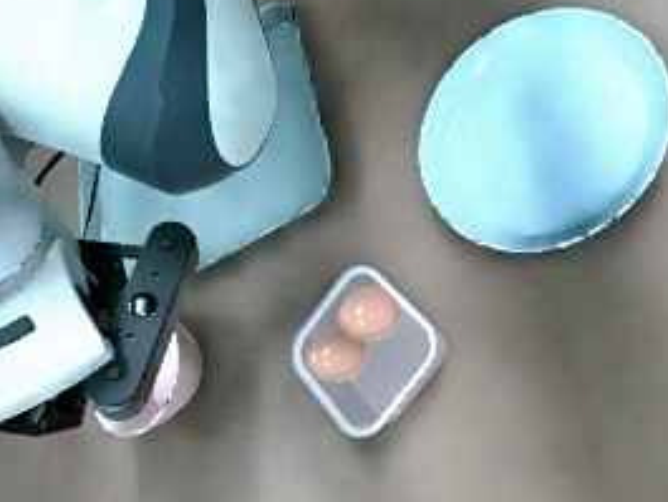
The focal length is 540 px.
(1) How far is the light blue plate at x=591, y=124 located from the egg at x=328, y=361, in cm? Number only.
Solution: 25.7
(2) So how far away from us is the egg at x=328, y=361 in this picture, in cm? Number only.
Solution: 40.7
(3) So how much further back is the spot at pixel x=210, y=195 than the spot at pixel x=104, y=56, then, in cm? Number only.
Solution: 36.5
(4) Of the light blue plate at x=591, y=124 and the spot at pixel x=149, y=500, which one is farther from the camera?
Solution: spot at pixel x=149, y=500
(5) Between the spot at pixel x=139, y=147 and the spot at pixel x=374, y=56, what's closest to the camera?
Solution: spot at pixel x=139, y=147
